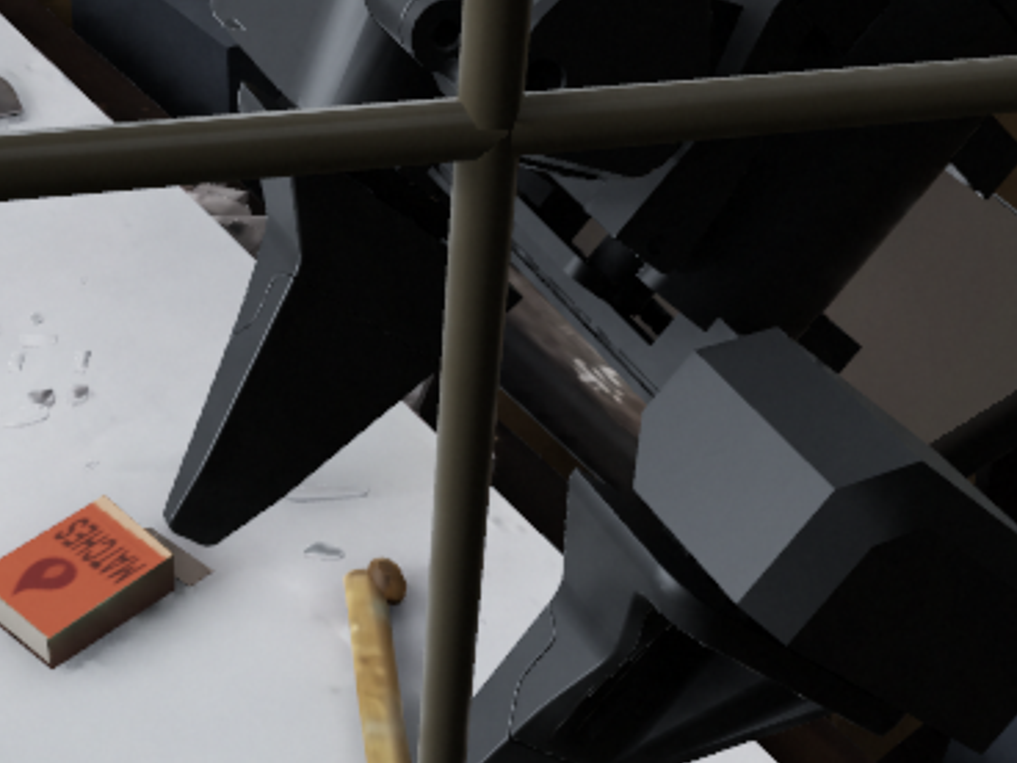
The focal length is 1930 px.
A grasp on the orange matchbox at (109, 545) requires a jaw opening of about 58 millimetres.
